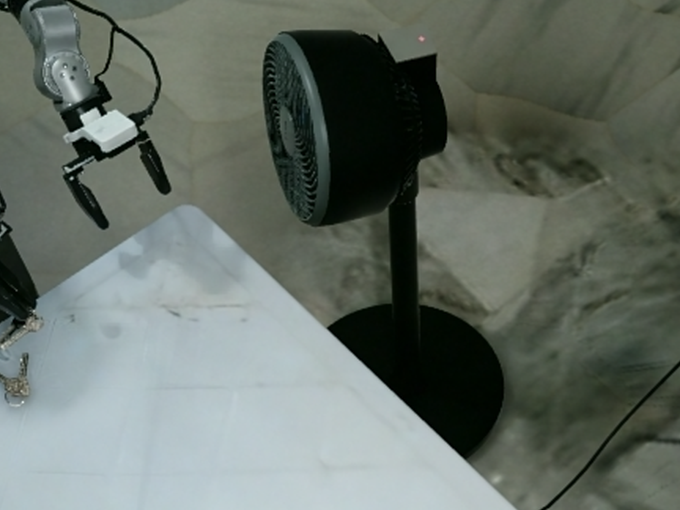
Operator: Estimate how far from the lens the keys at (30, 326) is. Reply in plain English.
Robot: Approximately 2.72 metres.
Operator: Would point (109, 454) be farther from the viewpoint than point (468, 337)? (Y/N)
Robot: N.
Operator: Of point (70, 225) and point (422, 145), which has the smaller depth? Reply in plain English.
Robot: Going with point (422, 145).
Operator: From the camera, how far is point (531, 458)? Reply in plain English.
Robot: About 3.53 metres from the camera.
Operator: camera to point (345, 99) longer than camera to point (630, 364)? (Y/N)
Robot: N.
Operator: I want to know how far the keys at (30, 326) is from point (468, 337). Reply in plain English.
Robot: It's about 1.06 metres.
